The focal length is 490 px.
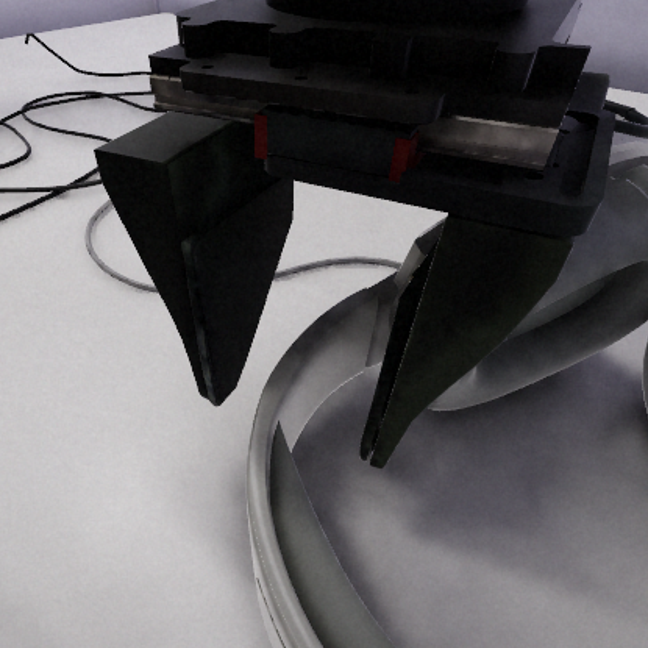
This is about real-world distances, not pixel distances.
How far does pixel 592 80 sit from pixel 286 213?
9.0 centimetres

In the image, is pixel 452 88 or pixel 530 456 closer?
pixel 452 88

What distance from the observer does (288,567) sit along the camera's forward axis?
0.11m

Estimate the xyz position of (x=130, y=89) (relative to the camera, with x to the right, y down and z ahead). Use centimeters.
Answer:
(-22.3, -26.1, 57.3)

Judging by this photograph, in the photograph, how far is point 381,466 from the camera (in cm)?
13.8

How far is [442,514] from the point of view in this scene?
0.17 meters

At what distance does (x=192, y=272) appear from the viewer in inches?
4.89

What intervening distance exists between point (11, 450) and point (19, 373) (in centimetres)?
4.5

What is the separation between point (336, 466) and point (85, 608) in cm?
9.4

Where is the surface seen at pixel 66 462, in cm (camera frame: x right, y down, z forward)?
(-9.6, 5.1, 16.7)

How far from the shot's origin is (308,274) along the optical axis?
0.28 metres

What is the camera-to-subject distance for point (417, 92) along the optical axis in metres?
0.09

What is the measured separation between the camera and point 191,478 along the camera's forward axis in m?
0.17

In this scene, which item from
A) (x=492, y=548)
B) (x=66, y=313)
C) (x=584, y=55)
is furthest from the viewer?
(x=66, y=313)

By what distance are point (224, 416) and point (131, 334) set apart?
7.1 cm

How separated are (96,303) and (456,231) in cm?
20.9

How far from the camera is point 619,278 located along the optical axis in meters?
0.20

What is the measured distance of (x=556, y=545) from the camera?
0.16m

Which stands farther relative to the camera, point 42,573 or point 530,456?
point 530,456

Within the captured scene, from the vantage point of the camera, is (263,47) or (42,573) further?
(42,573)

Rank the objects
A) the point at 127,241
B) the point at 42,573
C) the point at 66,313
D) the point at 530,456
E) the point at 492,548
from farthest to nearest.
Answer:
1. the point at 127,241
2. the point at 66,313
3. the point at 530,456
4. the point at 492,548
5. the point at 42,573

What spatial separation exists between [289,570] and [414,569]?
2.16 inches

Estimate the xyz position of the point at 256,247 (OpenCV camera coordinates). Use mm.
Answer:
(-21, -22, 151)
